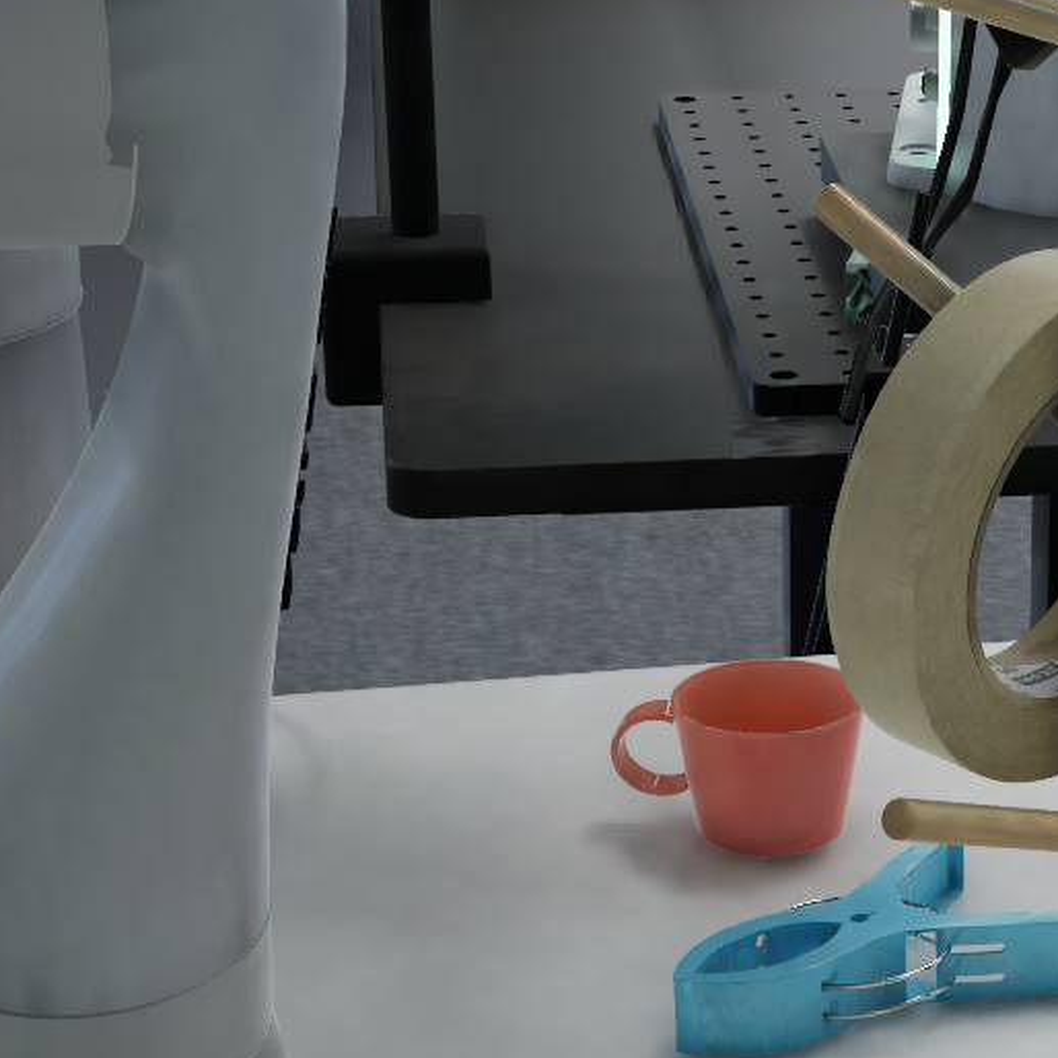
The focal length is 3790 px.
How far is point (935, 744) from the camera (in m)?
0.812
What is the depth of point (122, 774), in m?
0.696
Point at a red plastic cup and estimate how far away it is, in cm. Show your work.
Location: (797, 774)
Edge pixels: (615, 731), (853, 770)
Span in pixels = sqrt((853 - 615)**2 + (770 - 731)**2) = 241 px
Actual span ~ 7.3 cm
Distance = focal length * actual span / span in pixels = 3790 * 7.3 / 241 = 114.8 cm
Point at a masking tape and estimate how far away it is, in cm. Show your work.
Location: (1013, 318)
Edge pixels: (962, 290), (962, 767)
Span in pixels = 767 - 290 = 477 px
Actual span ~ 10.2 cm
Distance = focal length * actual span / span in pixels = 3790 * 10.2 / 477 = 81.0 cm
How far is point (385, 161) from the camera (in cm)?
176.7
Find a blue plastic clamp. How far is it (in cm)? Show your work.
Location: (896, 904)
Edge pixels: (673, 980), (1031, 911)
Span in pixels = sqrt((1031 - 673)**2 + (980 - 911)**2) = 365 px
Actual span ~ 10.2 cm
Distance = focal length * actual span / span in pixels = 3790 * 10.2 / 365 = 105.9 cm
